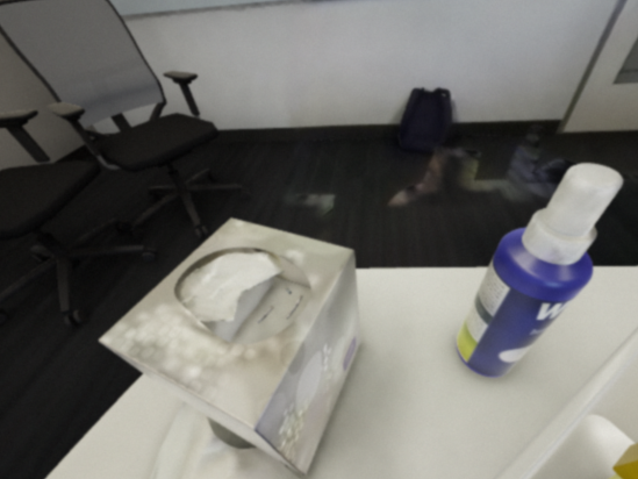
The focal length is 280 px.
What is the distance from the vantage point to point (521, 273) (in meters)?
0.152

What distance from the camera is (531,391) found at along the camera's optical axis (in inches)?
8.75

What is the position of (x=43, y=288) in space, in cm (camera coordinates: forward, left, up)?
(150.2, 133.7, -24.3)

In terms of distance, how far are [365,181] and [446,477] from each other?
1740 mm

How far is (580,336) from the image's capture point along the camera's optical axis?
0.246 meters

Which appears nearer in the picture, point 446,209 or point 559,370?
point 559,370

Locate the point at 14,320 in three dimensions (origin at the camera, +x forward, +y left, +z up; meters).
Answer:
(1.379, 1.347, -0.362)

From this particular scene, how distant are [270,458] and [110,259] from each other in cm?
173.6

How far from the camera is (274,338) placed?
15.0 centimetres

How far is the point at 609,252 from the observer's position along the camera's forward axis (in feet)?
3.811

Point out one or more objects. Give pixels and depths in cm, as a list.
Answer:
- chair (137,145): 138.1 cm
- blue spray bottle (535,286): 14.9 cm
- tissue box (236,360): 14.4 cm

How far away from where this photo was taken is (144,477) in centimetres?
22.8

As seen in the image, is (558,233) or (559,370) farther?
(559,370)

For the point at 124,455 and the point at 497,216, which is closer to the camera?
the point at 124,455

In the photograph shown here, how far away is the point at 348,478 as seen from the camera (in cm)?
20.5

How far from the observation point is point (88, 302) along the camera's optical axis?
1.392 m

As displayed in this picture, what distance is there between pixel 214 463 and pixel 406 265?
119.0 cm

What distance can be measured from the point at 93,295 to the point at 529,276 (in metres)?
1.745
